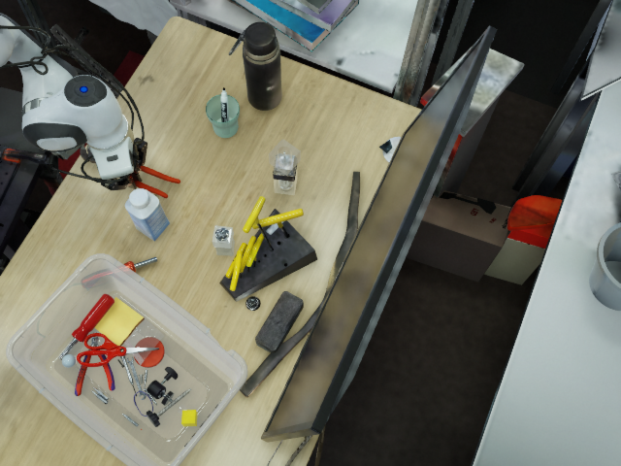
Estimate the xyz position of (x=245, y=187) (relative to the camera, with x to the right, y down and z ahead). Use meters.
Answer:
(-0.147, -0.102, 1.625)

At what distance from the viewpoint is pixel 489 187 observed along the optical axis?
2517 millimetres

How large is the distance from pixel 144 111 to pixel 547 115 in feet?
5.169

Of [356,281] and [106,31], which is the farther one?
[106,31]

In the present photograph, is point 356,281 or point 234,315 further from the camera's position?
point 234,315

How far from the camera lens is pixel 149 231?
152.5cm

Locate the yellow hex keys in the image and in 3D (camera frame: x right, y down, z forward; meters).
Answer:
(268, 221), at (-0.084, -0.022, 1.431)

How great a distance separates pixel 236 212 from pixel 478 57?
655 mm

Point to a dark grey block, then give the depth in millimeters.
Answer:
(276,327), 1467 millimeters

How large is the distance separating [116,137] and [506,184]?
5.140ft

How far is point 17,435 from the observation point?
4.620 feet

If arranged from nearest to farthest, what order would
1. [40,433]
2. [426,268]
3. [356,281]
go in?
[356,281]
[40,433]
[426,268]

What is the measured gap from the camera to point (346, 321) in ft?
3.630

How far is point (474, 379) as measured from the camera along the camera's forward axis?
2255 mm

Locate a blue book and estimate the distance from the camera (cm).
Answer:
(276, 16), 178.7 cm

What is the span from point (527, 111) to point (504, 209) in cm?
66.2

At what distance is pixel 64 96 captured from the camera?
1.263 m

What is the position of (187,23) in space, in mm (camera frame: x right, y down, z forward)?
(-306, -522, 1802)

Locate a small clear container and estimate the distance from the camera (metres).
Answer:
(223,235), 1.490 metres

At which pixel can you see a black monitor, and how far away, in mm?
[360,251], 1339 mm

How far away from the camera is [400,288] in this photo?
7.769 feet

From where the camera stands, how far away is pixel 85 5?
110.54 inches
